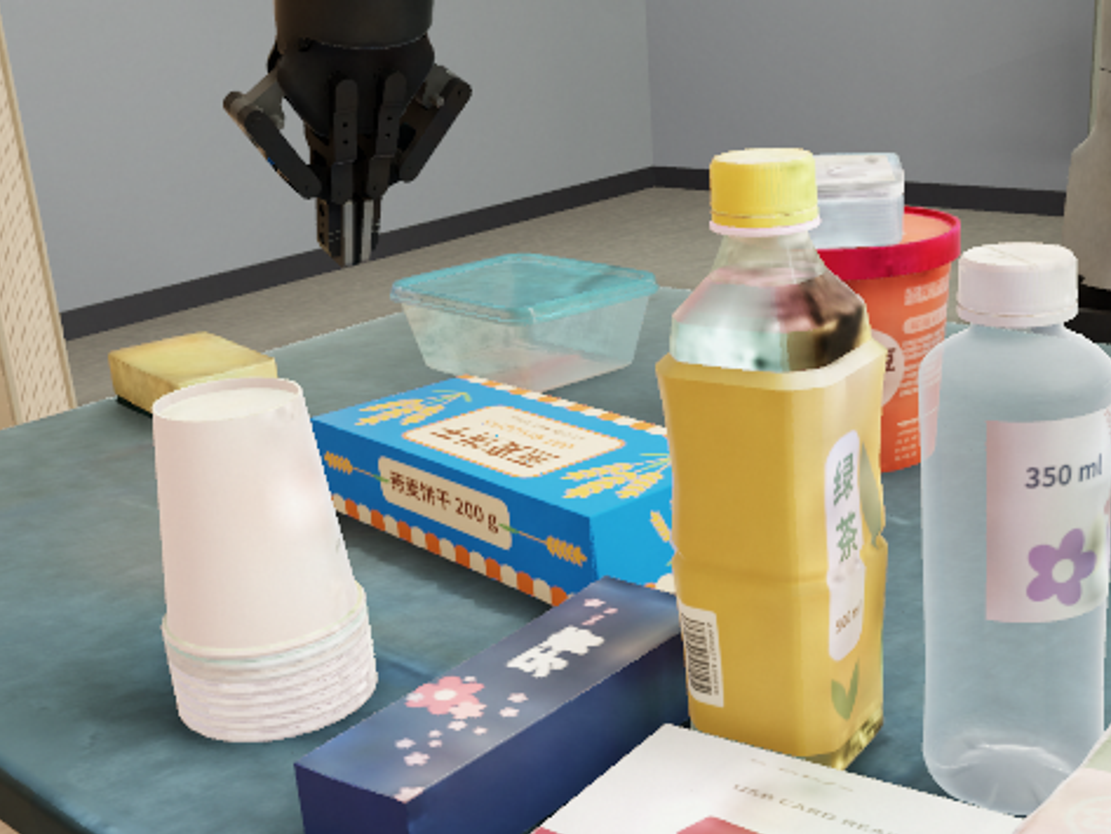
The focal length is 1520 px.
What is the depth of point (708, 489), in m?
0.471
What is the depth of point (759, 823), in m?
0.447
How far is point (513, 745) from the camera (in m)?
0.471
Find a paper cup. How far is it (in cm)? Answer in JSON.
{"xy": [254, 590], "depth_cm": 53.3}
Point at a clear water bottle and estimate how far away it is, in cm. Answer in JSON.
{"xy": [1020, 471], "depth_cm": 42.5}
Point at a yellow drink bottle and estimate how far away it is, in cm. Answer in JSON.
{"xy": [809, 668], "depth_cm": 47.7}
